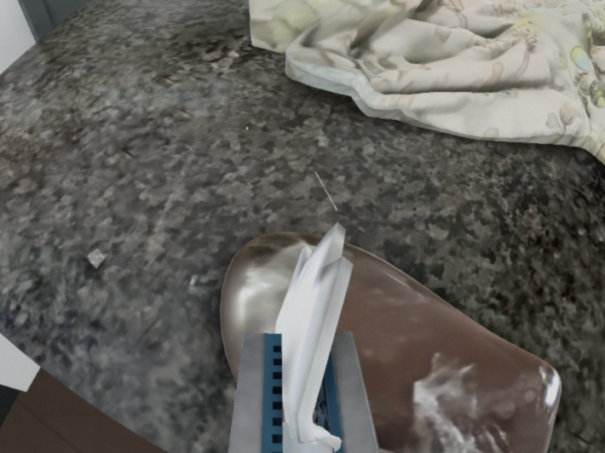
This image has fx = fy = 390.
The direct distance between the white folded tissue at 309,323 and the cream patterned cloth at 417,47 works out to 35.1cm.
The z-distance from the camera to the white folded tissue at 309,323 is 8.2cm.
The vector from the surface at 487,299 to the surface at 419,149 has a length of 13.7cm.
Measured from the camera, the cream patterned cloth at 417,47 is 34.9cm away.
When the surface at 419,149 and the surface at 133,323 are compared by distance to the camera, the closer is the surface at 133,323.
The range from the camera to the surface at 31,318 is 22.5cm.
